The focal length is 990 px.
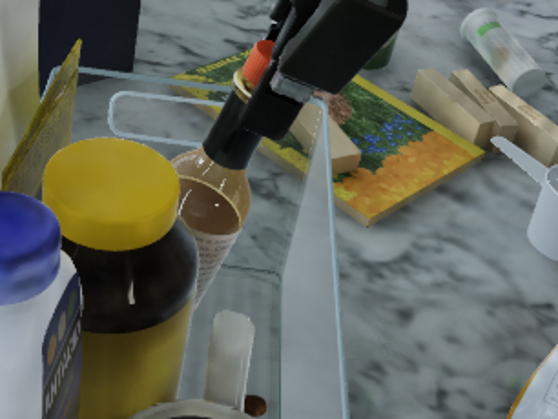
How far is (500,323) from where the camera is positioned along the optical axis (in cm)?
60.5

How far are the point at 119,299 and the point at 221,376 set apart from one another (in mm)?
70

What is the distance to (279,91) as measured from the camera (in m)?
0.423

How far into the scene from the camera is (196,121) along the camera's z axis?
2.333 ft

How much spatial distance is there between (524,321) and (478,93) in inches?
8.29

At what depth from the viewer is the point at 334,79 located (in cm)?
40.0

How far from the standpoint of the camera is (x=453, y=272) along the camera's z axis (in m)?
0.633

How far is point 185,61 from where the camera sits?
0.771 metres

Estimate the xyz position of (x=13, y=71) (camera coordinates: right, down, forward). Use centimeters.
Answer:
(-12.2, -6.3, 44.5)

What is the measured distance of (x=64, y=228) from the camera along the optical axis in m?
0.370

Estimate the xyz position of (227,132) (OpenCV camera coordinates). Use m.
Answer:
(-0.024, -0.036, 0.459)

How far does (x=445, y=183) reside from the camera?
2.311ft

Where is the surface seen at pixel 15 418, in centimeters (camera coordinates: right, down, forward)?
(-8.4, 6.6, 31.2)

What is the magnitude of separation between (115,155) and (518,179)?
40.4 cm

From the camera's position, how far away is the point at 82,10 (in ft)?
2.210
